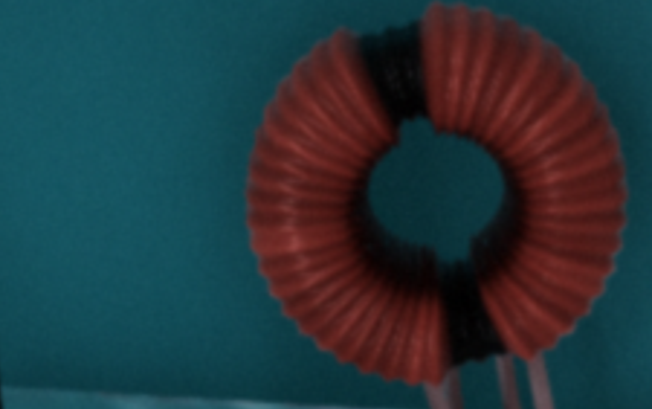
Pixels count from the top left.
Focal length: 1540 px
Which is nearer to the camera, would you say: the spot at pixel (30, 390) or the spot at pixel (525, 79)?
the spot at pixel (525, 79)

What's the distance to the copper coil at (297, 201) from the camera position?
4.2 inches

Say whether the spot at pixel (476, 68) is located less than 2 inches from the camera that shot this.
no

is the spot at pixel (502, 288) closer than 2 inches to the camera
no

